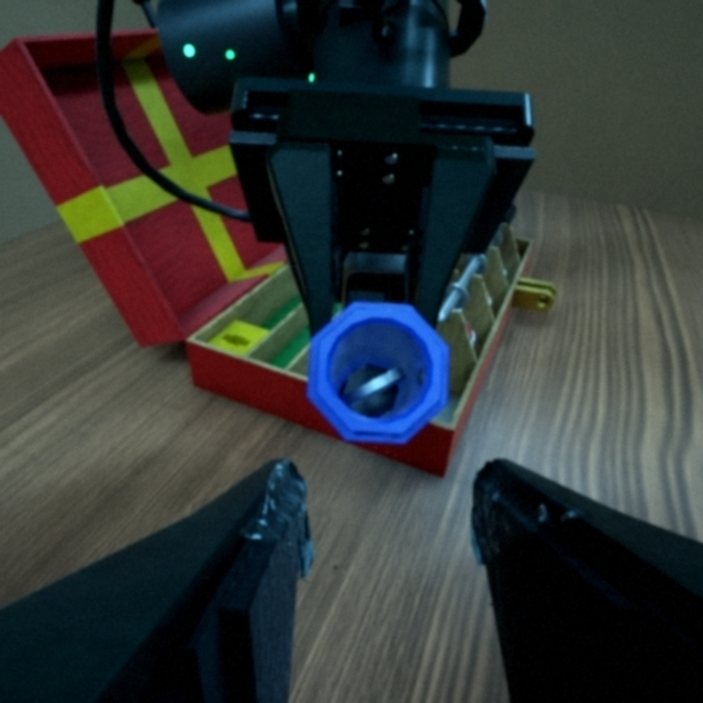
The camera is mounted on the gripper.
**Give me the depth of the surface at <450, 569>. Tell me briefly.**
Looks like 26 centimetres.

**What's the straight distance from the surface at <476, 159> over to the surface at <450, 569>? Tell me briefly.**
Around 20 centimetres.

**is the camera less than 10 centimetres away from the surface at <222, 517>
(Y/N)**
Y

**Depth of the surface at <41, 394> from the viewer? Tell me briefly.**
Depth: 35 centimetres.

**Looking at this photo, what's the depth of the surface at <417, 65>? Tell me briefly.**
Its depth is about 18 centimetres.

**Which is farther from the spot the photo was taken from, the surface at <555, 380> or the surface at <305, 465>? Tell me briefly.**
the surface at <555, 380>

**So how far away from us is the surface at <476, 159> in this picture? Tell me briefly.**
Depth: 16 centimetres.

